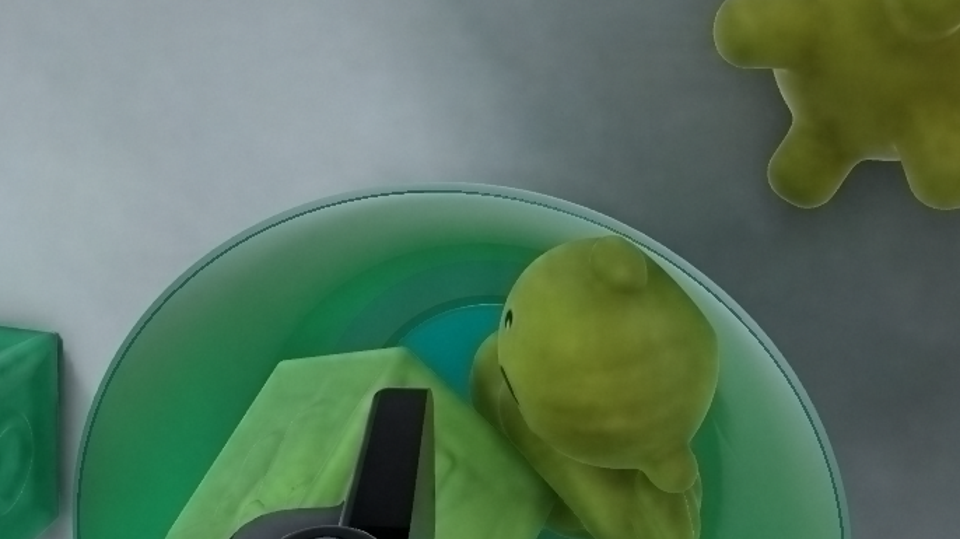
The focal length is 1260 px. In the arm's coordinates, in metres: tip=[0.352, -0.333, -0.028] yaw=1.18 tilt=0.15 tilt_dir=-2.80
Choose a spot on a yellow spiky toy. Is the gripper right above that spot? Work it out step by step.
Yellow spiky toy: at (917, 65)
Spot straight below the gripper: (729, 309)
Offset right in the image ≈ 0.032 m
Offset up in the image ≈ 0.039 m
Image right, in the arm's axes = (cos(yaw), sin(yaw)) = (cos(1.18), sin(1.18)) = (0.381, 0.925)
Image up, in the arm's axes = (-sin(yaw), cos(yaw)) = (-0.925, 0.381)
Move = offset right · image right + offset up · image up = 0.032 · (0.381, 0.925) + 0.039 · (-0.925, 0.381) = (-0.024, 0.044) m
New position = tip + move = (0.352, -0.333) + (-0.024, 0.044) = (0.328, -0.289) m
Distance to move = √((-0.024)² + 0.044²) = 0.050 m
Lined up (within 0.02 m)? 0.050 ≥ 0.02, so no
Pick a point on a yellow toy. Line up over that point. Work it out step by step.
Yellow toy: at (578, 385)
Spot straight below the gripper: (729, 309)
Offset right in the image ≈ -0.025 m
Offset up in the image ≈ -0.017 m
Image right, in the arm's axes = (cos(yaw), sin(yaw)) = (cos(1.18), sin(1.18)) = (0.381, 0.925)
Image up, in the arm's axes = (-sin(yaw), cos(yaw)) = (-0.925, 0.381)
Move = offset right · image right + offset up · image up = -0.025 · (0.381, 0.925) + (-0.017) · (-0.925, 0.381) = (0.006, -0.030) m
New position = tip + move = (0.352, -0.333) + (0.006, -0.030) = (0.358, -0.363) m
Distance to move = √(0.006² + (-0.030)²) = 0.031 m
Lined up to begin with (within 0.02 m)? 0.031 ≥ 0.02, so no
